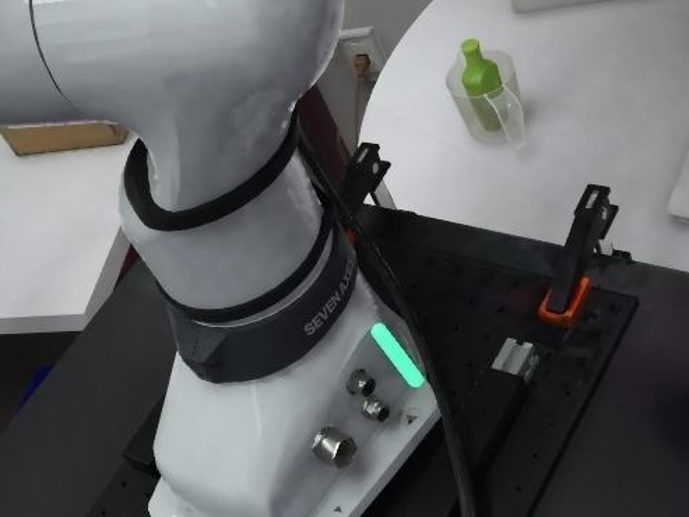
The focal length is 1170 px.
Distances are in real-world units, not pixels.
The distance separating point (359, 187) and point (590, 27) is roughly 0.6 metres.
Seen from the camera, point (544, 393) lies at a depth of 0.8 metres.
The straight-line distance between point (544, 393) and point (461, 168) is 0.6 metres.
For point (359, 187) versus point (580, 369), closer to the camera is point (580, 369).
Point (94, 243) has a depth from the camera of 1.5 metres.
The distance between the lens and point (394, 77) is 1.5 metres.
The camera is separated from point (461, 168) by 1.4 metres.
